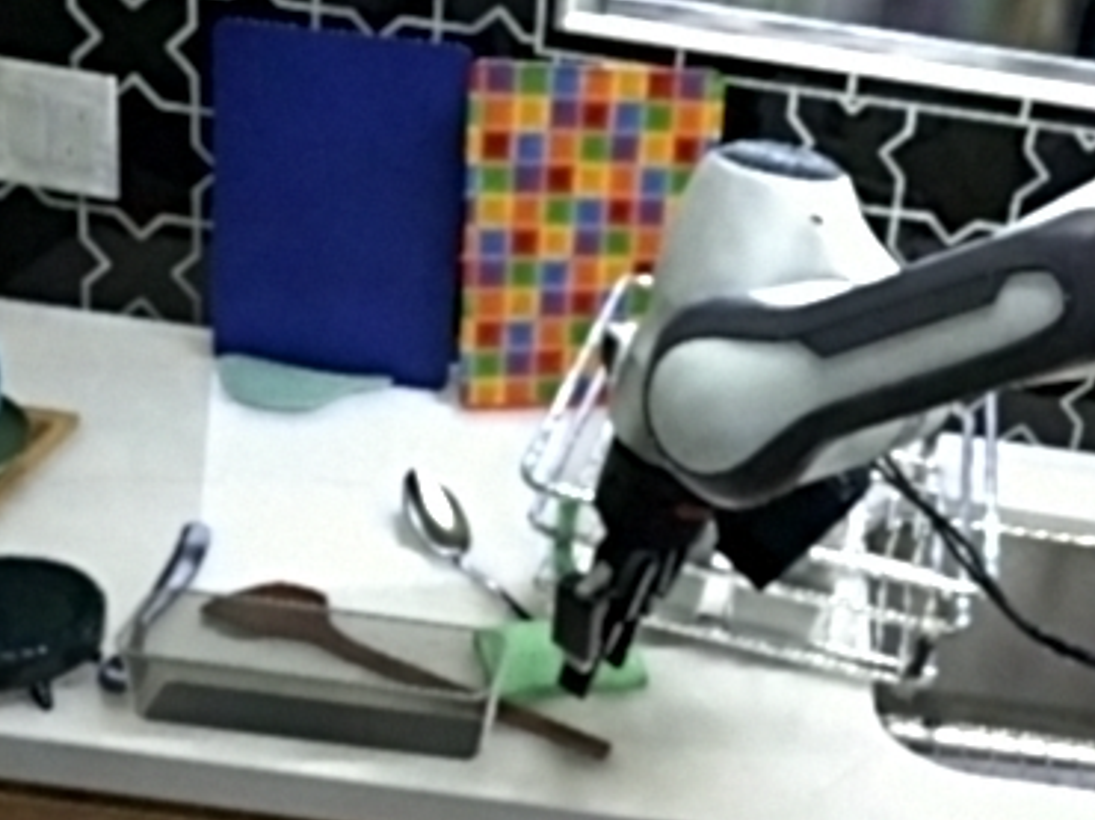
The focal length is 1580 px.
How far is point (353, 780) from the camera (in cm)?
96.4
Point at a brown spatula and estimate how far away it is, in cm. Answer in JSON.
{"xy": [519, 714], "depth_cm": 102.7}
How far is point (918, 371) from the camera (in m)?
0.66
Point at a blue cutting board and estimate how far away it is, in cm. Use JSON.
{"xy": [303, 282], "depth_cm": 143.9}
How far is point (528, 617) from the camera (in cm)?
114.1
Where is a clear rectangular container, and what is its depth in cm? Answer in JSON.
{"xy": [193, 646], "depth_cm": 102.3}
